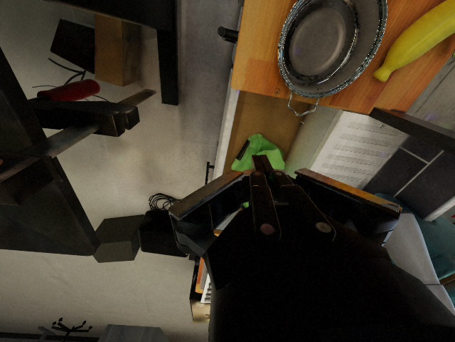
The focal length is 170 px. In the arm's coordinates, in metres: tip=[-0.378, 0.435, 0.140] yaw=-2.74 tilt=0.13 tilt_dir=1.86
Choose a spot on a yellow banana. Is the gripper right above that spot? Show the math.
Yellow banana: pixel (443, 13)
Where the gripper would land: (245, 111)
Error right in the picture ≈ 0.171 m
Error up in the picture ≈ 0.119 m
Picture right, in the arm's axes = (cos(yaw), sin(yaw)) = (cos(-2.74), sin(-2.74)) = (-0.920, -0.391)
Picture up, in the arm's axes = (-sin(yaw), cos(yaw)) = (0.391, -0.920)
Move = error right × picture right + error up × picture up = 0.171 × (-0.920, -0.391) + 0.119 × (0.391, -0.920) = (-0.111, -0.176) m
Goal = tip + move = (-0.378, 0.435) + (-0.111, -0.176) = (-0.489, 0.259) m
Distance to move = √((-0.111)² + (-0.176)²) = 0.208 m
Lined up (within 0.02 m)? 0.208 ≥ 0.02, so no
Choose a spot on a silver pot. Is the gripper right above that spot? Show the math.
Silver pot: pixel (325, 56)
Where the gripper would land: (245, 111)
Error right in the picture ≈ 0.082 m
Error up in the picture ≈ 0.087 m
Picture right, in the arm's axes = (cos(yaw), sin(yaw)) = (cos(-2.74), sin(-2.74)) = (-0.920, -0.391)
Picture up, in the arm's axes = (-sin(yaw), cos(yaw)) = (0.391, -0.920)
Move = error right × picture right + error up × picture up = 0.082 × (-0.920, -0.391) + 0.087 × (0.391, -0.920) = (-0.041, -0.112) m
Goal = tip + move = (-0.378, 0.435) + (-0.041, -0.112) = (-0.419, 0.323) m
Distance to move = √((-0.041)² + (-0.112)²) = 0.119 m
Lined up (within 0.02 m)? 0.119 ≥ 0.02, so no
